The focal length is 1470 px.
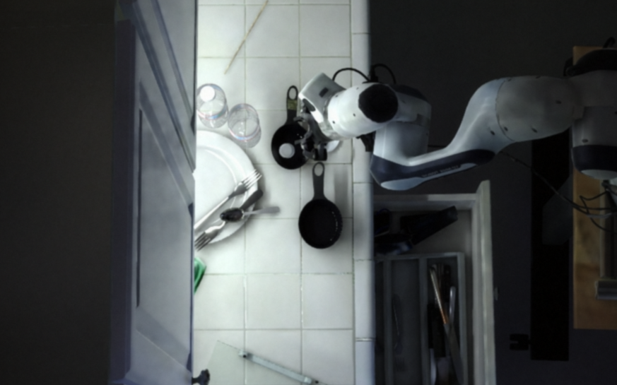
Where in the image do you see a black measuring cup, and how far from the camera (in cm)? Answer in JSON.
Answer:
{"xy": [317, 230], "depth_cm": 293.5}

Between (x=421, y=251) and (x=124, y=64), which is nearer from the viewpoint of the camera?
(x=124, y=64)

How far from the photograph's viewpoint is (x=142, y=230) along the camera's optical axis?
1.657 meters

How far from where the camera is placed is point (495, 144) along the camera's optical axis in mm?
2493

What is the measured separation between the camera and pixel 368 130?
2.603 metres

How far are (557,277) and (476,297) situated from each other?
2.530 ft

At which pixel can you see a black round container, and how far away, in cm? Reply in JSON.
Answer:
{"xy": [288, 135], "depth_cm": 298.2}

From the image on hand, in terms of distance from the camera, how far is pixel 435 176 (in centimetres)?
259.6

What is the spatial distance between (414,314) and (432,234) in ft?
0.570

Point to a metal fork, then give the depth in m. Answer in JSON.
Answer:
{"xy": [239, 188], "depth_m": 2.943}

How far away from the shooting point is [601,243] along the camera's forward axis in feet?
9.978

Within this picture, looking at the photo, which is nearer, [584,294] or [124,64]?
[124,64]

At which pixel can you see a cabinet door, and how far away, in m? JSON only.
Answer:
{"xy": [160, 356], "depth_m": 1.858}

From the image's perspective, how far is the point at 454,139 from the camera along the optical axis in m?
2.524

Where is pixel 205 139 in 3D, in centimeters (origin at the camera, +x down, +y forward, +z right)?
(-10.7, 296.3, -20.8)

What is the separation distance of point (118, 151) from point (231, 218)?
135.6cm

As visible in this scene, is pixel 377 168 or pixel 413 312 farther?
pixel 413 312

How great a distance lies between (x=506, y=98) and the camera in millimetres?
2435

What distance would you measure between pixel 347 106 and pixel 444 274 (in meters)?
0.643

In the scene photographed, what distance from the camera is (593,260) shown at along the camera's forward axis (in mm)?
3051

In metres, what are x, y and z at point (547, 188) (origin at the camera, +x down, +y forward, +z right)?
(-0.011, 3.812, 0.620)
